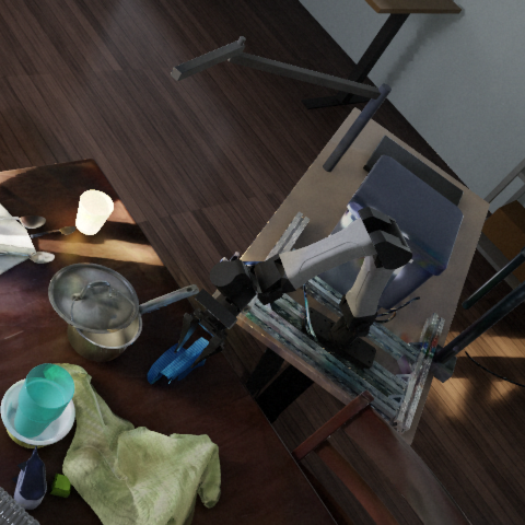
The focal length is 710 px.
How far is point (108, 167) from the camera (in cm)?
300.5
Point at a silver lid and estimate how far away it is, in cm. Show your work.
Pixel: (90, 304)
Opposite edges: (50, 281), (136, 315)
Span in pixels = √((136 − 50)² + (315 − 281)²) = 92 px
Physical span ≈ 19.4 cm
Depth = focal length × physical span ÷ span in pixels = 710 × 19.4 ÷ 92 = 149.7 cm
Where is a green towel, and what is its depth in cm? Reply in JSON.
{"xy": [96, 467], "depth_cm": 127.6}
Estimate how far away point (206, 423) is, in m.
1.50
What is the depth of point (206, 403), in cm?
153.5
